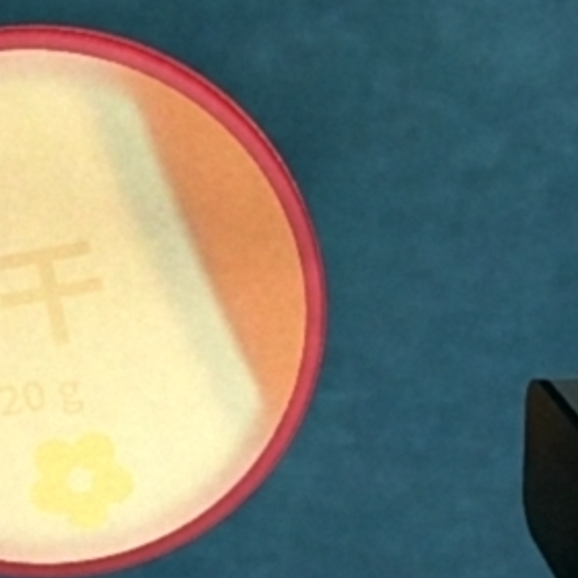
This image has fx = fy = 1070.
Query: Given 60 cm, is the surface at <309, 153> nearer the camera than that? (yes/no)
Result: Yes
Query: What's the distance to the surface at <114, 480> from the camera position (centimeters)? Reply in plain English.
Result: The camera sees the surface at <114, 480> at a depth of 23.4 cm.
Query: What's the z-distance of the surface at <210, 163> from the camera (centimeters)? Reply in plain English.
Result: The estimated depth of the surface at <210, 163> from the camera is 21.5 cm.
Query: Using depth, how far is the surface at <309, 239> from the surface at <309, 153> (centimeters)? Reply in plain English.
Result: The distance of the surface at <309, 239> from the surface at <309, 153> is about 11.2 cm.
